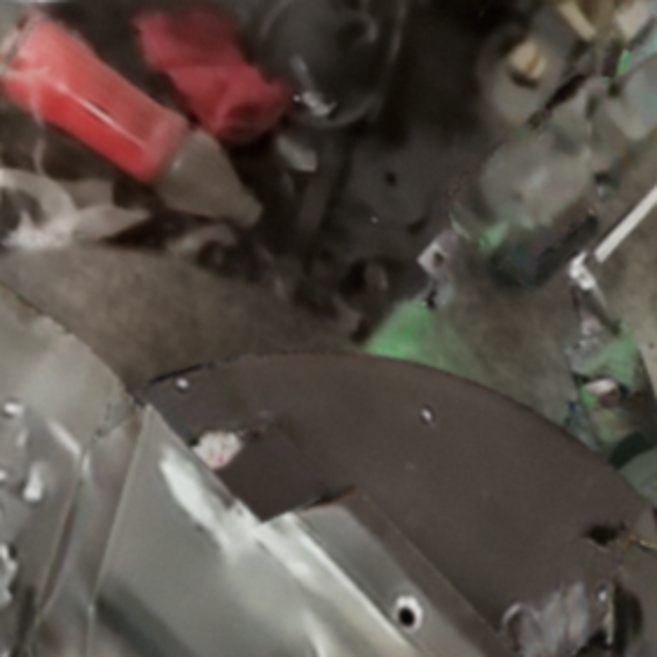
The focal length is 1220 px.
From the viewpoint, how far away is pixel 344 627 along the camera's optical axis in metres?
0.27

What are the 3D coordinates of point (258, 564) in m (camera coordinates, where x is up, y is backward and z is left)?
(-0.052, -0.263, 0.015)

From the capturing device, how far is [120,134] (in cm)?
103.9

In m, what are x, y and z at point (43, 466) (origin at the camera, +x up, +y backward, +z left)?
(-0.032, -0.282, 0.067)

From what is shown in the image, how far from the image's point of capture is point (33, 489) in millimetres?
278

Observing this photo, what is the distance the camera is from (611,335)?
0.56m

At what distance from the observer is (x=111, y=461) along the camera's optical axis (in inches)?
10.63

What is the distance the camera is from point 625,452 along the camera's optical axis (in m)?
0.56

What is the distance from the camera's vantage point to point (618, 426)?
570 millimetres

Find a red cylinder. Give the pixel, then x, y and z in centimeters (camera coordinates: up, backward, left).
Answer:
(73, 73), at (20.6, -102.2, 20.9)

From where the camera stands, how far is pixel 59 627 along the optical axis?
0.821 feet
